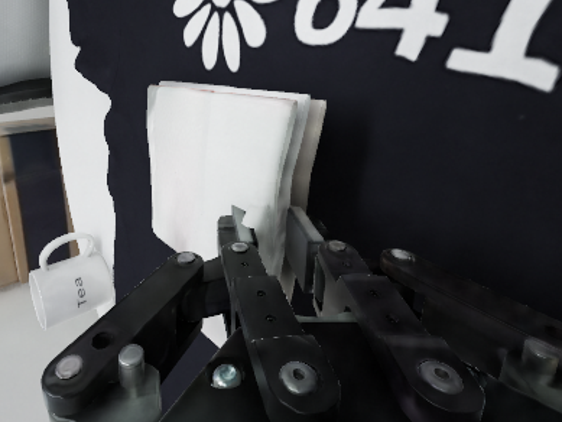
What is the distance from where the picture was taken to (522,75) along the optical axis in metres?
0.142

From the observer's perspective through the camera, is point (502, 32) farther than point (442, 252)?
No

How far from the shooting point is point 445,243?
0.579 ft

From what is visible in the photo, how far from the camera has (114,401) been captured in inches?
3.01

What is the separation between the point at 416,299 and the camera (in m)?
0.193

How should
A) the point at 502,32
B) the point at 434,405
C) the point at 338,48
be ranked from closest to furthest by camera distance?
the point at 434,405
the point at 502,32
the point at 338,48

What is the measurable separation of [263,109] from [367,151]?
0.065 m

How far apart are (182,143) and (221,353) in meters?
0.169

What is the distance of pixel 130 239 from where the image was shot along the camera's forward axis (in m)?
0.397

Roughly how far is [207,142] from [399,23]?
3.85 inches

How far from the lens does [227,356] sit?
0.086m

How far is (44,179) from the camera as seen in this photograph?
3.564 ft

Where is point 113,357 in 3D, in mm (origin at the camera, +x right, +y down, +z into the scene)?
(-39, 32, 78)

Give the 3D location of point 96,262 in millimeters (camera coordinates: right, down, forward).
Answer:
(-275, 72, 485)

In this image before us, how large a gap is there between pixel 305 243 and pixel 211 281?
4.0cm

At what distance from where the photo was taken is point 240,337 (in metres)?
0.091
